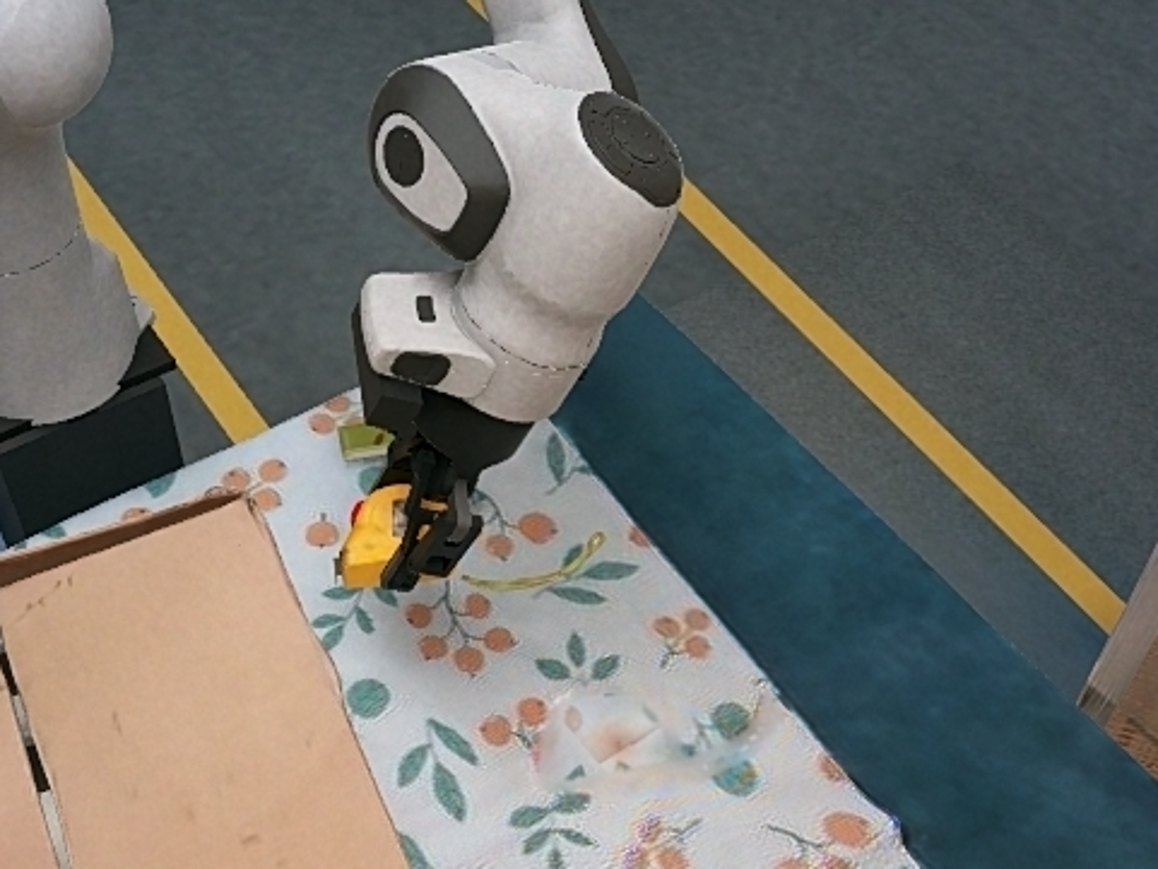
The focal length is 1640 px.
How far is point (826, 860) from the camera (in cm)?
107.5
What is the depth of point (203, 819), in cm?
87.7
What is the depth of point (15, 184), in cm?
109.4
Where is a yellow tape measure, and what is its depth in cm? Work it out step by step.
Location: (386, 518)
Opposite edges: (352, 587), (393, 486)
Size in the image = sqrt((393 - 352)^2 + (587 - 486)^2) = 109 px
Real size ≈ 7.3 cm
Depth = focal length * real size / size in the image = 1640 * 7.3 / 109 = 109.8 cm
